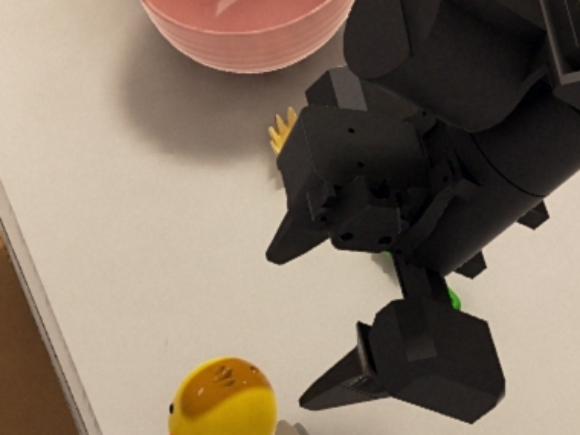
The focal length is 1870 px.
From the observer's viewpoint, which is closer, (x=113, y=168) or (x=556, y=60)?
(x=556, y=60)

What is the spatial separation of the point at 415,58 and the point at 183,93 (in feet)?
1.476

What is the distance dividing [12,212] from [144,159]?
87 mm

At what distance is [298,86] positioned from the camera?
1.179 metres

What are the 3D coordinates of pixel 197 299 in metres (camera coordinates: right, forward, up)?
(-0.054, 1.087, -0.048)

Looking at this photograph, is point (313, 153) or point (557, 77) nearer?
point (557, 77)

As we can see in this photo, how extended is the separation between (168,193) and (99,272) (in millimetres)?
69

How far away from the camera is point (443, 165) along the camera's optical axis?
824 millimetres

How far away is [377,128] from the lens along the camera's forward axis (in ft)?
2.747

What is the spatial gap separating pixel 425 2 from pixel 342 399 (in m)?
0.215

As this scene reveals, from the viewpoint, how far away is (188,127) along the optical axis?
116.9cm

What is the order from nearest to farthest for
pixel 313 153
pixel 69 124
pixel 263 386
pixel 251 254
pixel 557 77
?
pixel 557 77, pixel 313 153, pixel 263 386, pixel 251 254, pixel 69 124

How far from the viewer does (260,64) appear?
114.2 cm

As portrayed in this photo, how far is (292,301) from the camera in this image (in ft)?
3.537

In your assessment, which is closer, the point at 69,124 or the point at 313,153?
the point at 313,153

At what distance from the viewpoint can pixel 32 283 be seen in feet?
3.650

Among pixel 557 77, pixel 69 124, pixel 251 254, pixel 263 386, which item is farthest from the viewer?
pixel 69 124

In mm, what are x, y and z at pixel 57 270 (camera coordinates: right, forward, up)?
(-138, 1112, -32)

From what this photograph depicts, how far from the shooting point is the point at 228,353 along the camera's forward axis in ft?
3.482

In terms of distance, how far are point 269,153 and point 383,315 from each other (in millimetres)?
338

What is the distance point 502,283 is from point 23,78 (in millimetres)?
350

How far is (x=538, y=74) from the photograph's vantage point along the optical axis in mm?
775

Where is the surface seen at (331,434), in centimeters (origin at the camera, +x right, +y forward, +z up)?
(2.3, 102.1, -11.8)
